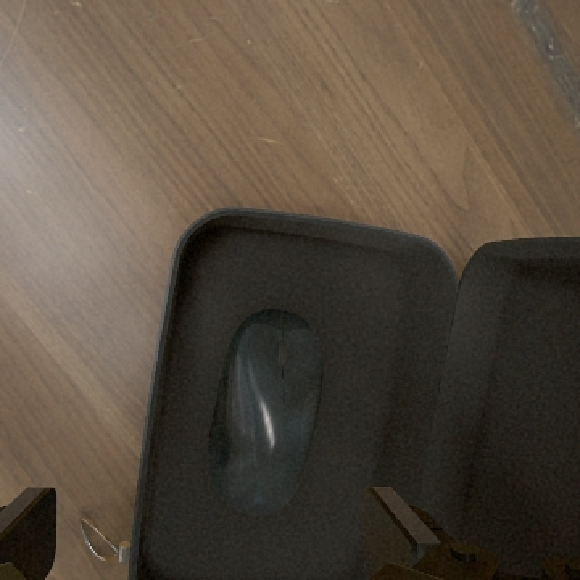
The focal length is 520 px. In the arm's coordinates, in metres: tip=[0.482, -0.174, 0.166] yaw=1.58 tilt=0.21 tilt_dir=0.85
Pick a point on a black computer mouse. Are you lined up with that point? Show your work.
Black computer mouse: pixel (258, 372)
Going straight down, the gripper lands at: (175, 367)
Error right in the picture ≈ 0.044 m
Error up in the picture ≈ 0.004 m
Picture right, in the arm's axes = (cos(yaw), sin(yaw)) = (cos(1.58), sin(1.58)) = (-0.009, 1.000)
Picture up, in the arm's axes = (-sin(yaw), cos(yaw)) = (-1.000, -0.009)
Move = error right · picture right + error up · picture up = 0.044 · (-0.009, 1.000) + 0.004 · (-1.000, -0.009) = (-0.004, 0.044) m
Goal = tip + move = (0.482, -0.174) + (-0.004, 0.044) = (0.478, -0.130) m
Length of the move = √((-0.004)² + 0.044²) = 0.044 m
Lined up (within 0.02 m)? 0.044 ≥ 0.02, so no
